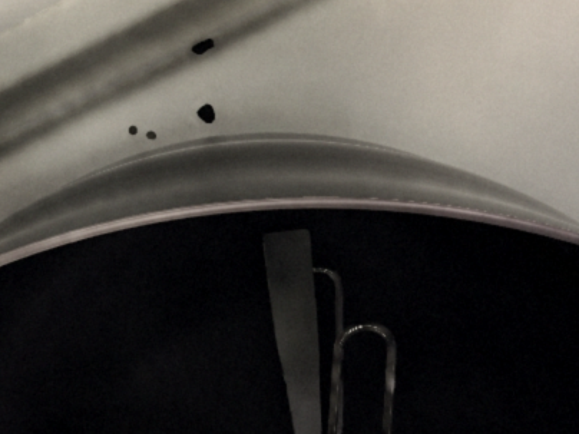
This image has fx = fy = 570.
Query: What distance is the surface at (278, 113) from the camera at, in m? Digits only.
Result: 0.174
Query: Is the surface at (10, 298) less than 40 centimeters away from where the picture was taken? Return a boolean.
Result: True
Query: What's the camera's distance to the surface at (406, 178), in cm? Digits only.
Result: 10.0
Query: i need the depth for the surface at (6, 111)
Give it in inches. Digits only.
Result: 5.9
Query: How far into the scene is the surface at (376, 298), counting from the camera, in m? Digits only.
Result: 0.191
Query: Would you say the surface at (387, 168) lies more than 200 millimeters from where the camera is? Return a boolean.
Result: False
